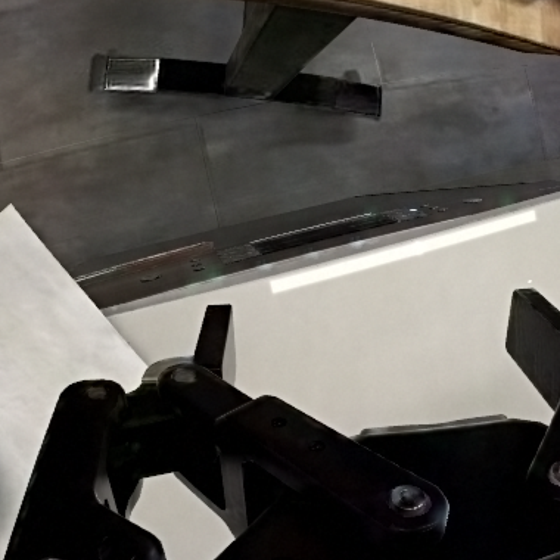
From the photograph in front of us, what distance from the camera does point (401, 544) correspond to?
0.067 meters

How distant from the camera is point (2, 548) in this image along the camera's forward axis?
32.7 cm

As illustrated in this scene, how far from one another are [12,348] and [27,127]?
0.930 meters

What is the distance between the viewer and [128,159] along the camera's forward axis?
3.715 feet

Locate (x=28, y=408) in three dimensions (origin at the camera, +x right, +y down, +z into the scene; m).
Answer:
(-0.163, 0.087, 0.322)

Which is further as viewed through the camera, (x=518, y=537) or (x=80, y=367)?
(x=80, y=367)

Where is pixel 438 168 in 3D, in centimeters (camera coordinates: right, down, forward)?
(39.8, -27.4, 129.7)

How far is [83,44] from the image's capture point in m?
1.075

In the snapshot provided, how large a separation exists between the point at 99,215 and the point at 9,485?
2.892 feet

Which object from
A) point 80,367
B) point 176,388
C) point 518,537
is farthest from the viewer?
point 80,367

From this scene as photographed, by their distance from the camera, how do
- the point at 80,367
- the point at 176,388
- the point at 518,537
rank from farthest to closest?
1. the point at 80,367
2. the point at 176,388
3. the point at 518,537

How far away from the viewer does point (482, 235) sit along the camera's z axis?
0.382 metres

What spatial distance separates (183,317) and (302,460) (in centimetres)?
26.8

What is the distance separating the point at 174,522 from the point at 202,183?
910 millimetres

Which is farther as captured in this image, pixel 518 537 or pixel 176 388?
pixel 176 388

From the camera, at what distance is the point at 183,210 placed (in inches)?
46.16

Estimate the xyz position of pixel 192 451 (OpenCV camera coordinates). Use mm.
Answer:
(-19, 37, 113)

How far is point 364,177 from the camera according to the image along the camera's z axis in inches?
49.45

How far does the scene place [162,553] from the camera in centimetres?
6.8

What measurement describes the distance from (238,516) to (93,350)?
25.2 centimetres

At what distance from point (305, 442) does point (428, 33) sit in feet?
4.554

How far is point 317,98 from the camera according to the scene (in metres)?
1.095
